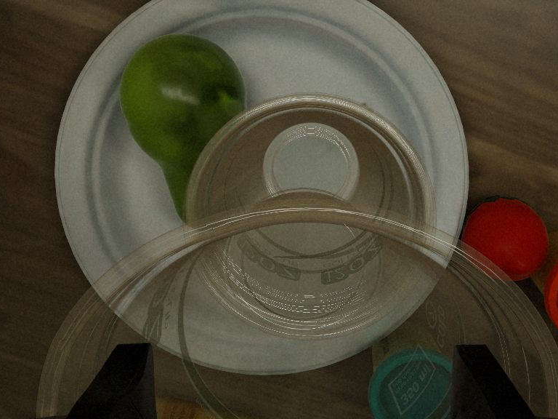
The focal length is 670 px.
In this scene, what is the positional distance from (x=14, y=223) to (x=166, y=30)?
0.475 feet

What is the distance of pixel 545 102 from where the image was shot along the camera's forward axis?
35.7 cm

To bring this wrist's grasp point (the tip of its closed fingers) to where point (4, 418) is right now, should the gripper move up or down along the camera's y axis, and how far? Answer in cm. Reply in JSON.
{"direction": "down", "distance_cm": 9.2}

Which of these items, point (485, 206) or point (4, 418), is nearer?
point (485, 206)

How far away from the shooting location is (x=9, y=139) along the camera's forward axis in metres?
0.375

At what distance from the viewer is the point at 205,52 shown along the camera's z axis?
0.310 meters

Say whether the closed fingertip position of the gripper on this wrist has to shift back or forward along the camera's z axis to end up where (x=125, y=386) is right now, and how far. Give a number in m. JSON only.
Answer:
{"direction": "back", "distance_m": 0.025}

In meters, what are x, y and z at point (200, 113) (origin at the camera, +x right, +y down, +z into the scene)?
(-0.035, -0.043, 0.304)

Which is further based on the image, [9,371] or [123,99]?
[9,371]

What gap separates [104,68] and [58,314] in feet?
0.498

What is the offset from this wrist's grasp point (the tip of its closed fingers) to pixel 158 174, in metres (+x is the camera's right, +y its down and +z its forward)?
(-0.073, -0.056, 0.223)

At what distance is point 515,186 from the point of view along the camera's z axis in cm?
36.9

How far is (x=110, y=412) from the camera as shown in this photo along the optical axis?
11.6 centimetres

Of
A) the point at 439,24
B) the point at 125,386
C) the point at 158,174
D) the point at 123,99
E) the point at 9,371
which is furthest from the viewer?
the point at 9,371

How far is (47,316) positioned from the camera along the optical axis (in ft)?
1.314

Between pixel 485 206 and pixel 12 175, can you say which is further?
pixel 12 175

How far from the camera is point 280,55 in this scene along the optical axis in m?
0.356

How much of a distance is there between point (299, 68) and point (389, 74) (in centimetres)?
4.9

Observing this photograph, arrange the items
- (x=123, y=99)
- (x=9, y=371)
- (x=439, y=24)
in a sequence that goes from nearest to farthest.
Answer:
(x=123, y=99)
(x=439, y=24)
(x=9, y=371)

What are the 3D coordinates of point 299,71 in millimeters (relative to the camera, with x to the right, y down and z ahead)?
(11, -74, 358)

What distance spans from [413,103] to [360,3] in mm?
58

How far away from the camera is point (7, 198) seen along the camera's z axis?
15.11 inches

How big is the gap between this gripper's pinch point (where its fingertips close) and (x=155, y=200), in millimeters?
243

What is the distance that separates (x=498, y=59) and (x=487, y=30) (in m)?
0.016

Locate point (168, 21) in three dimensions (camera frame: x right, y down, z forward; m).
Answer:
(-0.055, -0.094, 0.336)

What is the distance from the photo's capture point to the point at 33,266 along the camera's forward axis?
39.3cm

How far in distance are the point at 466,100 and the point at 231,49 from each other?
0.427 feet
